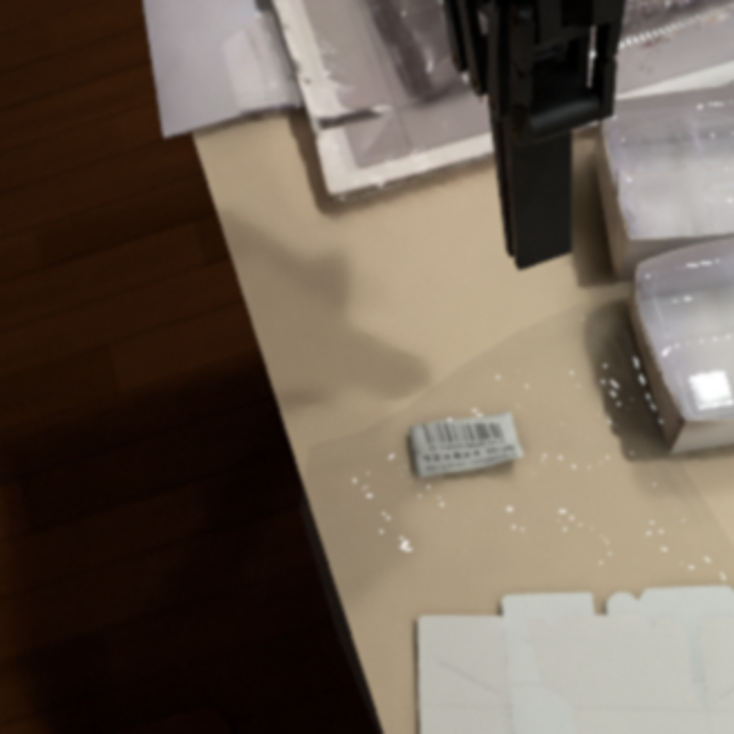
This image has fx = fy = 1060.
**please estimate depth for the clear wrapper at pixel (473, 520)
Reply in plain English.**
Looks like 51.3cm.

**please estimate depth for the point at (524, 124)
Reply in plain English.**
Looks like 36.4cm.

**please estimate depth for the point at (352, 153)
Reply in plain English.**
Looks like 59.4cm.

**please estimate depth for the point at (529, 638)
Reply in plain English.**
Looks like 49.0cm.

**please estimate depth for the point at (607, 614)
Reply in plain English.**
Looks like 49.4cm.

